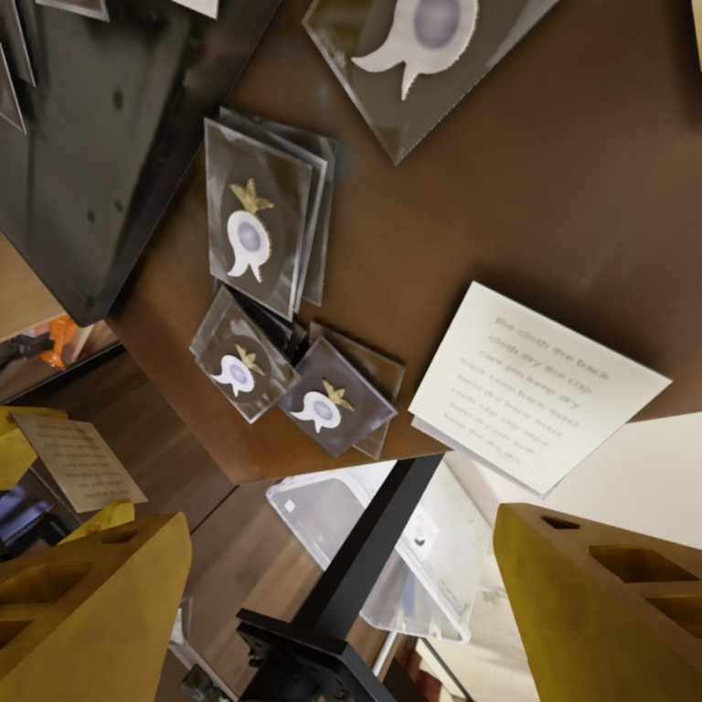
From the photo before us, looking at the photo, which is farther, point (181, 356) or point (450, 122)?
point (181, 356)

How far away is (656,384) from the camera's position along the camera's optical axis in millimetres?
96

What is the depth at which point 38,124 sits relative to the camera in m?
0.162

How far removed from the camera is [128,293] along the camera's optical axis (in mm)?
233

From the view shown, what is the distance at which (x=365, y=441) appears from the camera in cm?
17.7

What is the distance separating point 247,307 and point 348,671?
34.7 centimetres

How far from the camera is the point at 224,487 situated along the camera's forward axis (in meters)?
1.112

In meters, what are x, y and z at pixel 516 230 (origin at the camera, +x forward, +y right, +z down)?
(0.103, 0.043, -0.031)

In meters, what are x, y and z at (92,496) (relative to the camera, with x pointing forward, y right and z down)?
(0.178, -0.115, 0.065)

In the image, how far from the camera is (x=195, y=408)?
263 mm

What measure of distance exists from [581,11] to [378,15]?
43mm

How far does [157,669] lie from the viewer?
0.074 meters

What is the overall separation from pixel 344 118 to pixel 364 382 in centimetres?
8.7

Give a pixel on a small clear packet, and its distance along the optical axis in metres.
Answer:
[268, 240], 0.133 metres

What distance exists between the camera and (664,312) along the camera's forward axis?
3.72 inches

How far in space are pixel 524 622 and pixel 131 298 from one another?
24.0 cm

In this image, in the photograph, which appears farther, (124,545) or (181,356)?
(181,356)

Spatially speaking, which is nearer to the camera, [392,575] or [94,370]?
[94,370]
